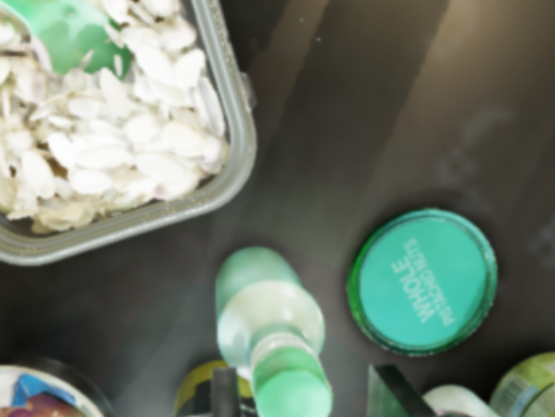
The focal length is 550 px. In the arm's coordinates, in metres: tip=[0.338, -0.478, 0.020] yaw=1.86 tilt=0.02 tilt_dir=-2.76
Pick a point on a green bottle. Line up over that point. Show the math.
Green bottle: at (266, 300)
Going straight down, the gripper lands at: (301, 388)
Offset right in the picture ~ -0.005 m
Offset up in the picture ~ 0.014 m
Picture right, in the arm's axes = (cos(yaw), sin(yaw)) = (cos(1.86), sin(1.86)) = (-0.285, 0.958)
Picture up, in the arm's axes = (-sin(yaw), cos(yaw)) = (-0.958, -0.285)
Move = offset right * picture right + offset up * picture up = -0.005 * (-0.285, 0.958) + 0.014 * (-0.958, -0.285) = (-0.012, -0.009) m
Target = tip + move = (0.338, -0.478) + (-0.012, -0.009) = (0.326, -0.487) m
Distance to move = sqrt((-0.012)**2 + (-0.009)**2) = 0.015 m
Lined up to begin with (within 0.02 m)? 0.015 < 0.02, so yes
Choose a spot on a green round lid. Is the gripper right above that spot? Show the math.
Green round lid: at (420, 298)
Going straight down, the gripper lands at: (301, 388)
Offset right in the picture ~ 0.100 m
Offset up in the picture ~ -0.014 m, after correcting for the viewing angle (in raw pixels, the point is above the landing spot)
Picture right, in the arm's axes = (cos(yaw), sin(yaw)) = (cos(1.86), sin(1.86)) = (-0.285, 0.958)
Picture up, in the arm's axes = (-sin(yaw), cos(yaw)) = (-0.958, -0.285)
Move = offset right * picture right + offset up * picture up = 0.100 * (-0.285, 0.958) + (-0.014) * (-0.958, -0.285) = (-0.015, 0.100) m
Target = tip + move = (0.338, -0.478) + (-0.015, 0.100) = (0.323, -0.378) m
Distance to move = sqrt((-0.015)**2 + 0.100**2) = 0.101 m
Lined up (within 0.02 m)? 0.101 >= 0.02, so no
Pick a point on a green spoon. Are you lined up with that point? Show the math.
Green spoon: at (61, 49)
Going straight down, the gripper lands at: (301, 388)
Offset right in the picture ~ -0.098 m
Offset up in the picture ~ 0.121 m
Picture right, in the arm's axes = (cos(yaw), sin(yaw)) = (cos(1.86), sin(1.86)) = (-0.285, 0.958)
Picture up, in the arm's axes = (-sin(yaw), cos(yaw)) = (-0.958, -0.285)
Move = offset right * picture right + offset up * picture up = -0.098 * (-0.285, 0.958) + 0.121 * (-0.958, -0.285) = (-0.088, -0.128) m
Target = tip + move = (0.338, -0.478) + (-0.088, -0.128) = (0.250, -0.606) m
Distance to move = sqrt((-0.088)**2 + (-0.128)**2) = 0.155 m
Lined up (within 0.02 m)? 0.155 >= 0.02, so no
